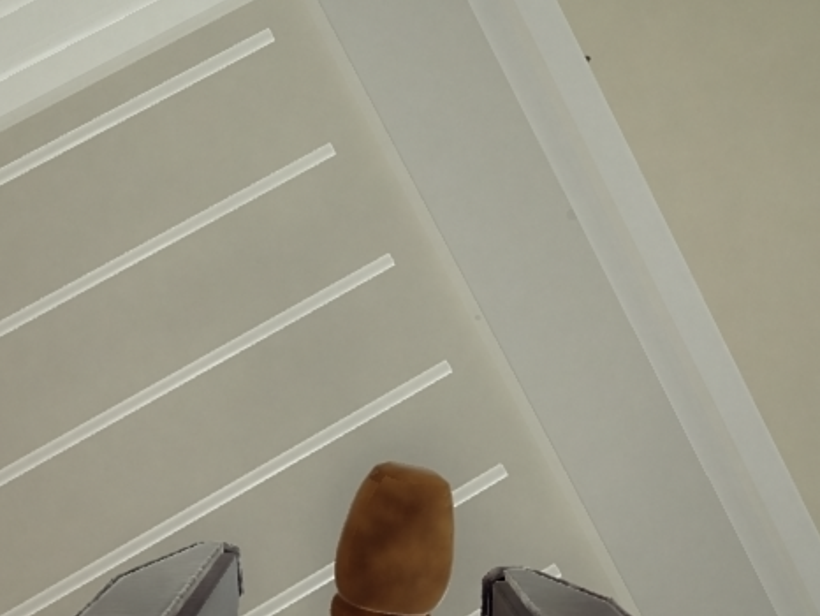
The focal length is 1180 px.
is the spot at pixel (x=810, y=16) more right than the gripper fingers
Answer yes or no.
Yes.
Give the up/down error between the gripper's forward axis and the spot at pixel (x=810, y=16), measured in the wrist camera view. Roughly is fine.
Up 5 centimetres.
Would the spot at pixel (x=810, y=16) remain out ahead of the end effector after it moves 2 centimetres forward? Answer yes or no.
Yes.
